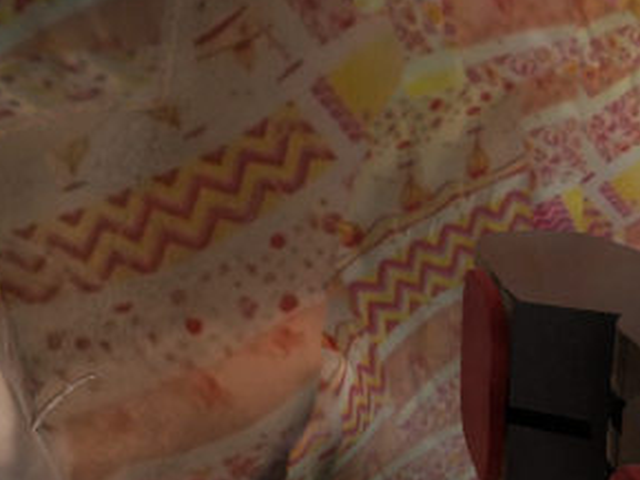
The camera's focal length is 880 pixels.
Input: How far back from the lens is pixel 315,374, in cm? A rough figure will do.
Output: 45 cm
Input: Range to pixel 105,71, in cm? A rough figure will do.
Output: 42 cm
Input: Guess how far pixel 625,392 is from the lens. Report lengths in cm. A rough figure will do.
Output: 12 cm
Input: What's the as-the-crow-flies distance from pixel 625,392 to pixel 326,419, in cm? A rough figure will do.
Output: 34 cm
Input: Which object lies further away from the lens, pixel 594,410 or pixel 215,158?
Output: pixel 215,158
